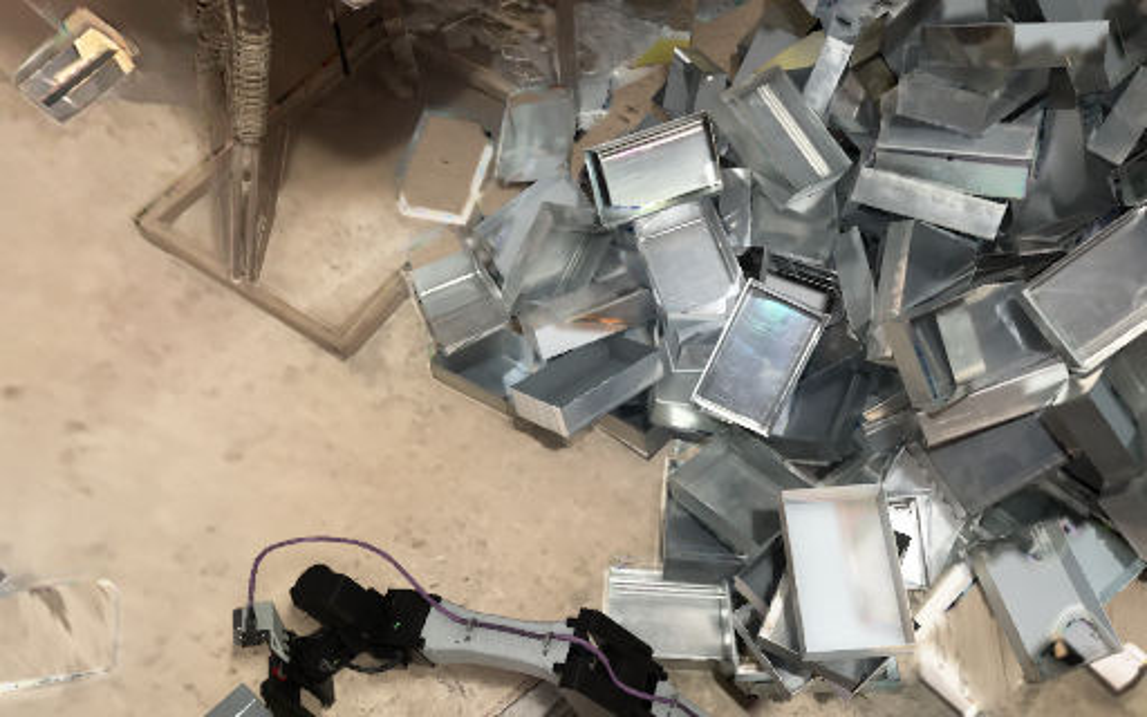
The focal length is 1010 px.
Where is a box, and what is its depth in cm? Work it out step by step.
Position in the image: (1033, 606)
Edges: (999, 622), (1088, 579)
Apparent size = √((1088 − 999)² + (622 − 579)²) = 99 px
True size ≈ 14.2 cm
Depth = focal length × true size ÷ apparent size = 1010 × 14.2 ÷ 99 = 144.9 cm
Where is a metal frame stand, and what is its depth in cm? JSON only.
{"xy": [254, 128], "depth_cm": 163.1}
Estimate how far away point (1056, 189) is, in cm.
140.5
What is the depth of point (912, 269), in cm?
142.1
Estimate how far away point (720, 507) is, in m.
1.539
